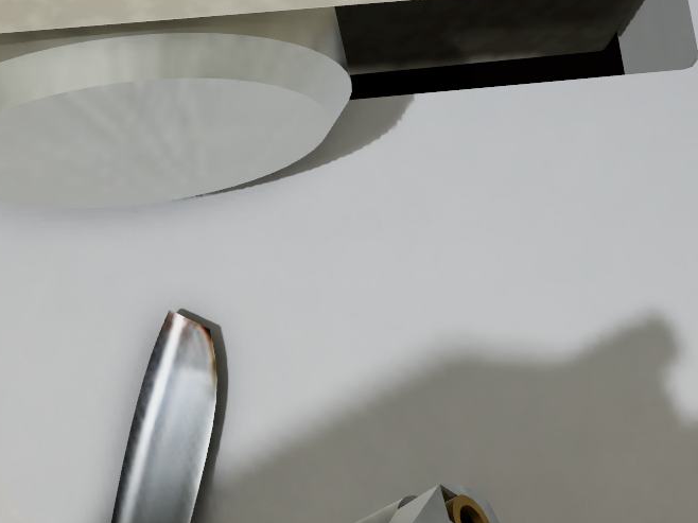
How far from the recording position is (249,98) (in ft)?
0.978

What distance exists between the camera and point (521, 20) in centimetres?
39.8

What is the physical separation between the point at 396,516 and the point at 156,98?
12.6 centimetres

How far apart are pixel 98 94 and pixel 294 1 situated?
37mm

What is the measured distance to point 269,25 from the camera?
292 mm

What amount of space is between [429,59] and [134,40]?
0.138 m

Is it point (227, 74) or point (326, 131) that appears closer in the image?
point (227, 74)

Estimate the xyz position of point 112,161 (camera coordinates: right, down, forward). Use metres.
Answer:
(-0.036, -0.015, 0.317)

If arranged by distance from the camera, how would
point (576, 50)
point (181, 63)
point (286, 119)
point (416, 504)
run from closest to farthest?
point (416, 504)
point (181, 63)
point (286, 119)
point (576, 50)

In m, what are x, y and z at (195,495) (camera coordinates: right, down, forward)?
(-0.025, 0.038, 0.337)

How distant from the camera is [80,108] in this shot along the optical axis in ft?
0.960

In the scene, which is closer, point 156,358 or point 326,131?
point 326,131

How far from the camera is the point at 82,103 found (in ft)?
0.954

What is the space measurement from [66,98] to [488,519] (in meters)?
0.124

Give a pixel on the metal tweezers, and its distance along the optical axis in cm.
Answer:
(174, 450), 33.9 cm

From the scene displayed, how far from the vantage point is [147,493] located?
337mm

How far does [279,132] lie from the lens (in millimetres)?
315

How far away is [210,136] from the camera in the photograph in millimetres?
312
